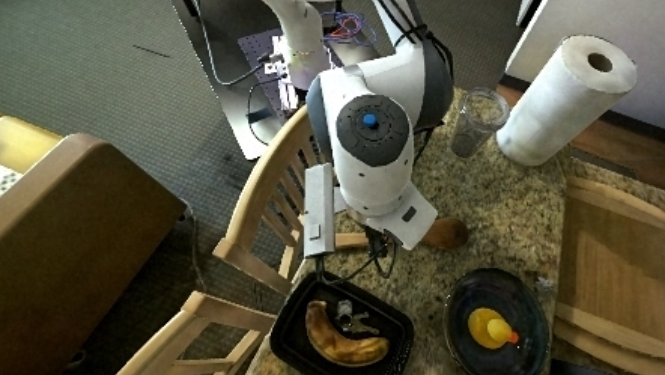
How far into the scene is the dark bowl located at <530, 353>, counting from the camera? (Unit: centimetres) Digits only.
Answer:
51.7
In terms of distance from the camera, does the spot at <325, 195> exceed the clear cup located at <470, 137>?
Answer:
No
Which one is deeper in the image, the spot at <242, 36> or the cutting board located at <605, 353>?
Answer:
spot at <242, 36>
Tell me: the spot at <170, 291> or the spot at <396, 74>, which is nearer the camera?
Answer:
spot at <396, 74>
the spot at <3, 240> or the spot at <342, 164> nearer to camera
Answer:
spot at <342, 164>
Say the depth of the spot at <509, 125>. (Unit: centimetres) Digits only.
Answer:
66.5
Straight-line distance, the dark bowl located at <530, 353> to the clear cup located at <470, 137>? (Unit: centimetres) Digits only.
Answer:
41.8
